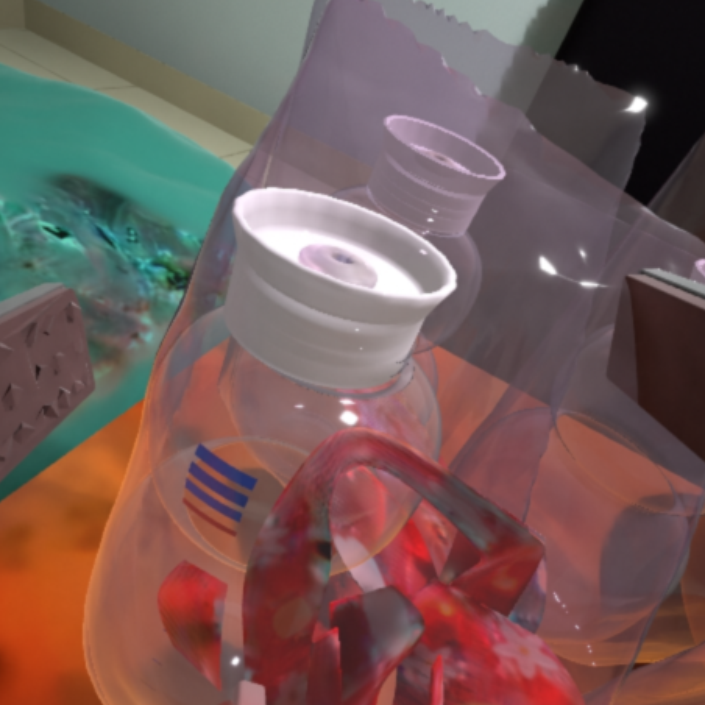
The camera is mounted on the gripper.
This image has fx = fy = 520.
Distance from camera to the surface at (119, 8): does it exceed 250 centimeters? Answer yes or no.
no
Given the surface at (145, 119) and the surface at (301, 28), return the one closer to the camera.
surface at (145, 119)
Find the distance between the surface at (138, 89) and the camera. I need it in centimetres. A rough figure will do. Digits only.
148
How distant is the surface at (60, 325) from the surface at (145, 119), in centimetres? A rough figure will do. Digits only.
65
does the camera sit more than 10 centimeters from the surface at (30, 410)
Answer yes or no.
no
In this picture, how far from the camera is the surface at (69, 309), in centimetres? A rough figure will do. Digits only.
9
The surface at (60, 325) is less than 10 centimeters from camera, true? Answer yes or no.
yes
